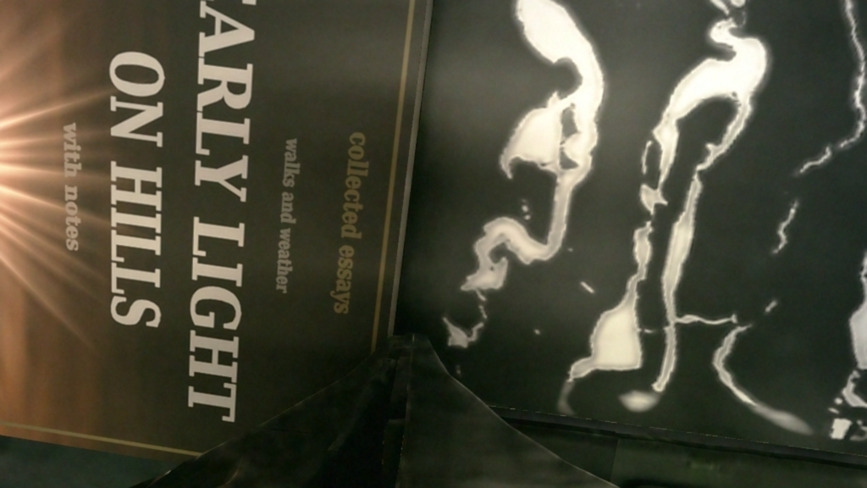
Prompt: Pixel (641, 2) on the left side of the tool? Return a boolean.
Response: False

Prompt: find the forward offset of pixel (641, 2) from the fingertips along the tool axis
In inches, please.
Response: Approx. 2 inches

Prompt: How far must I translate sideways so my jaws align with pixel (774, 299) (inches)?
Response: 4 inches to the right

Prompt: Looking at the image, is pixel (162, 206) situated on the gripper's left or right?
Response: Left

